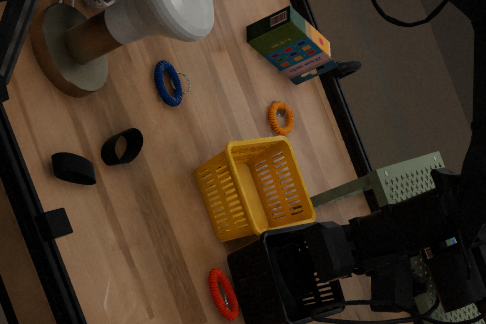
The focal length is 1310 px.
Of the wide black rubber band at pixel column 69, row 162 and the blue ring at pixel column 167, row 67, the lower depth value goes to the wide black rubber band.
Judging by eye, the yellow basket at pixel column 242, row 216 is 1.5 meters from the camera.
